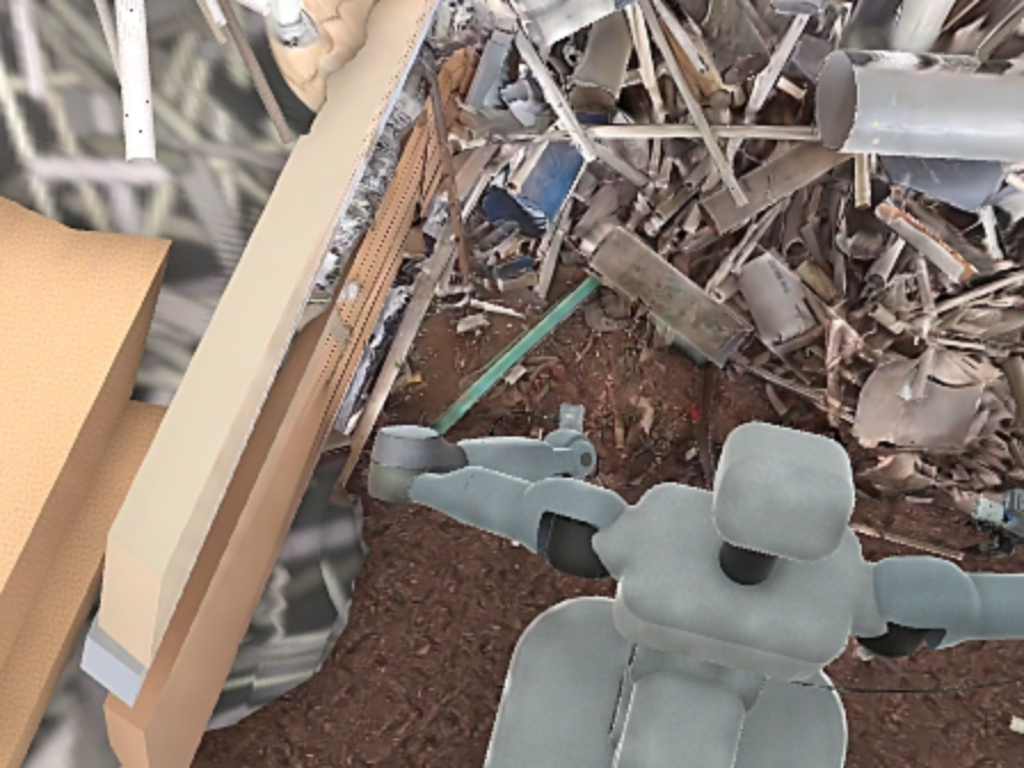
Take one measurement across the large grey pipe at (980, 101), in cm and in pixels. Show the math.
True size ≈ 16.8 cm
Opposite edges: (978, 159), (983, 62)
Apparent size = √((983 − 978)² + (159 − 62)²) = 97 px
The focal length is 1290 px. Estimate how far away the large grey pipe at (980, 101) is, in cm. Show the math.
Depth = focal length × true size / apparent size = 1290 × 16.8 / 97 = 223.4 cm
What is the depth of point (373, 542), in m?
2.57
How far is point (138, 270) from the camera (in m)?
2.35
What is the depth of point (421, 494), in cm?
192.9
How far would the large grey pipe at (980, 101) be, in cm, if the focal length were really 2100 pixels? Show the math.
Depth = focal length × true size / apparent size = 2100 × 16.8 / 97 = 363.7 cm
